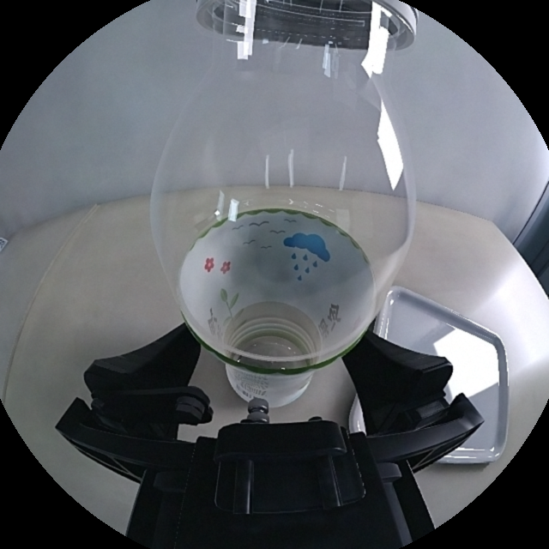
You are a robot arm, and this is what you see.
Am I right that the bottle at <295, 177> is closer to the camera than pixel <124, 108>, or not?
Yes.
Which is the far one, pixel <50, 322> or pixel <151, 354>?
pixel <50, 322>
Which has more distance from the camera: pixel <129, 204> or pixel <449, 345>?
pixel <129, 204>
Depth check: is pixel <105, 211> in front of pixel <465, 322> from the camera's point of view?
No.
